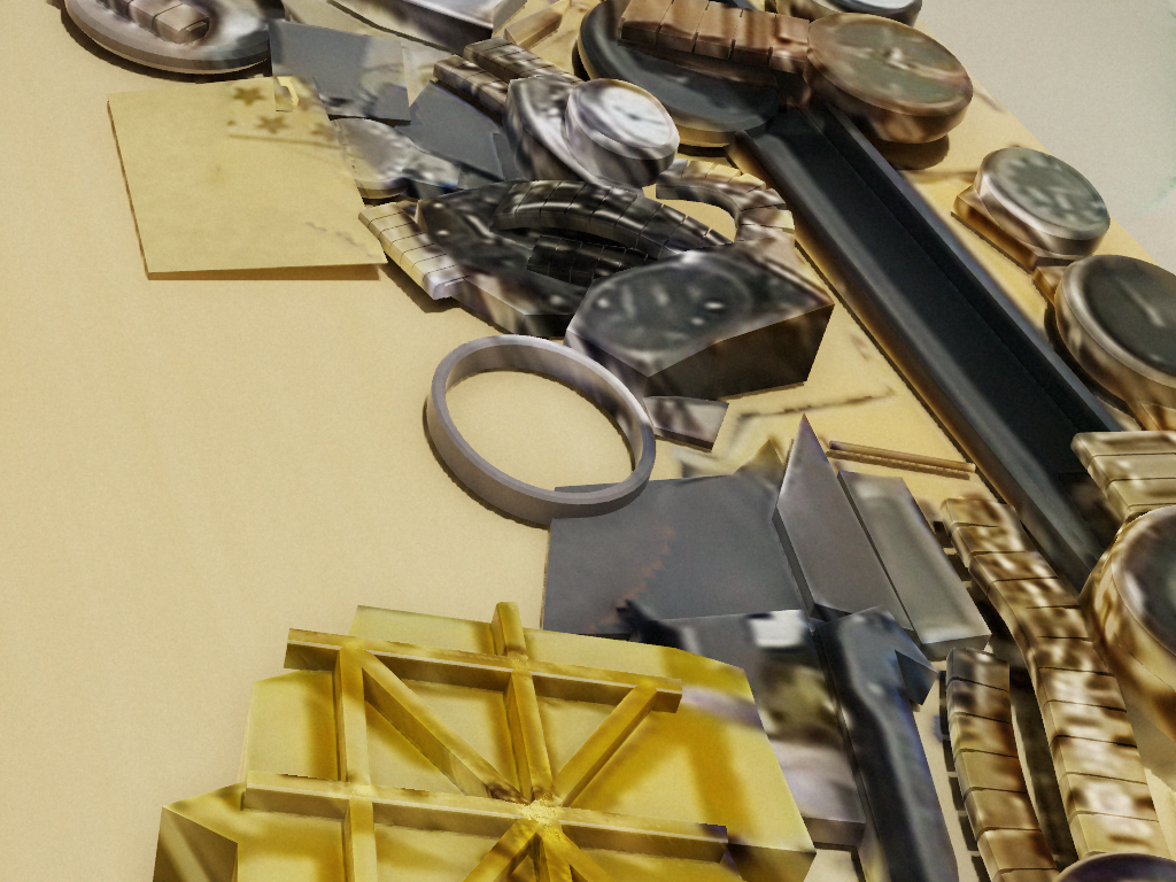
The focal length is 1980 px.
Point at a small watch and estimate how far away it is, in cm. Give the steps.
Location: (1020, 192)
Opposite edges: (980, 165), (1095, 251)
Span in pixels = √((1095 - 980)² + (251 - 165)²) = 144 px
Physical span ≈ 2.5 cm
Depth = focal length · physical span / span in pixels = 1980 · 2.5 / 144 = 34.4 cm
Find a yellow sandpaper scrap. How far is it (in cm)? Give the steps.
Location: (202, 144)
Opposite edges: (130, 190), (349, 167)
Span in pixels = √((349 - 130)² + (190 - 167)²) = 220 px
Physical span ≈ 3.4 cm
Depth = focal length · physical span / span in pixels = 1980 · 3.4 / 220 = 30.6 cm
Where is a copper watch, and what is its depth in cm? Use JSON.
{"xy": [868, 74], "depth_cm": 35.6}
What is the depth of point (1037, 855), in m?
0.233
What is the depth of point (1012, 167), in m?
0.350
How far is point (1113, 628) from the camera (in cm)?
25.5
